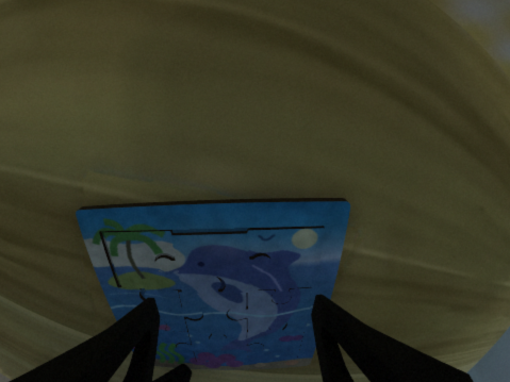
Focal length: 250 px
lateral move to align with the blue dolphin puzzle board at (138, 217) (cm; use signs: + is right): -4.8
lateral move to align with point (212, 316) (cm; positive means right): -1.4
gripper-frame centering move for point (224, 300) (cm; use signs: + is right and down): -0.6, 2.4
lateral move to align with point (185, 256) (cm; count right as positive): -2.6
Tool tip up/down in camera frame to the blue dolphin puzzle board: up
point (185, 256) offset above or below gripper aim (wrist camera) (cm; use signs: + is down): -0.8
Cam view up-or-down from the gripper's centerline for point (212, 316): down
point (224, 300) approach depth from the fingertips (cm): 3.0
